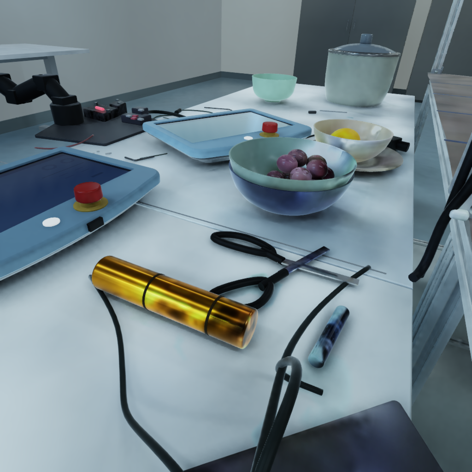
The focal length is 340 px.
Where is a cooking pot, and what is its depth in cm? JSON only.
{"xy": [344, 82], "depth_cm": 107.9}
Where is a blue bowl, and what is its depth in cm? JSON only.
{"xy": [309, 202], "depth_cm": 41.4}
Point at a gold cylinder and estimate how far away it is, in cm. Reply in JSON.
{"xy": [165, 299], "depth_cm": 28.4}
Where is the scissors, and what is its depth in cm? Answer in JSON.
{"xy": [265, 282], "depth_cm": 33.5}
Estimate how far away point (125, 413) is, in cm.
21.4
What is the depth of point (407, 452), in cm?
18.8
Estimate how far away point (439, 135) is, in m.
0.688
